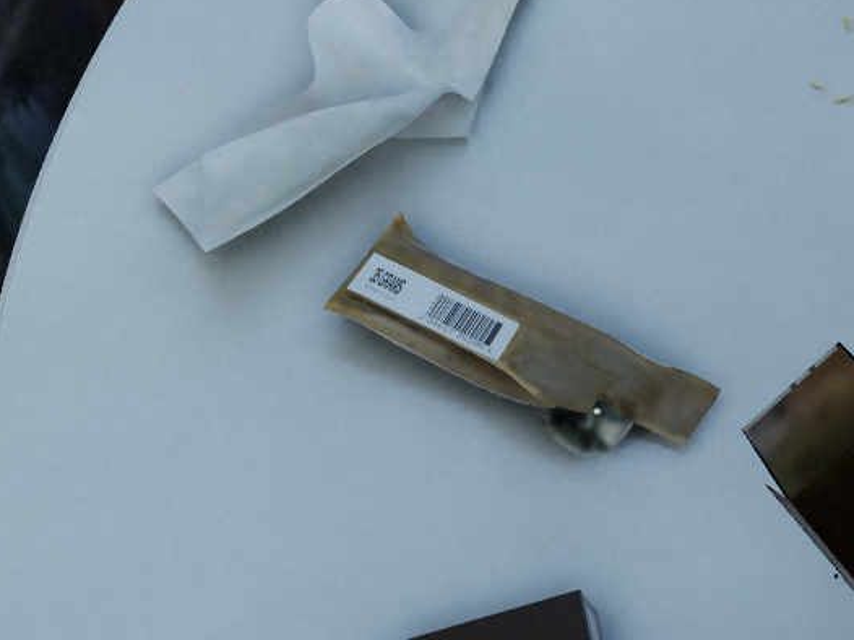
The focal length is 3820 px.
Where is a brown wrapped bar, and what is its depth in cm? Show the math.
Location: (544, 374)
Opposite edges: (360, 262), (685, 441)
Span in the image = sqrt((685 - 360)^2 + (441 - 262)^2) = 371 px
Actual span: about 13.7 cm
Depth = focal length * actual span / span in the image = 3820 * 13.7 / 371 = 141.1 cm
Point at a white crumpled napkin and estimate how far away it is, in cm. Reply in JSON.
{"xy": [424, 67], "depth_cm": 139.8}
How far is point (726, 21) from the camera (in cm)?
137.2
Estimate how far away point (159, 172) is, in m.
1.43
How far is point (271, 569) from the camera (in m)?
1.34
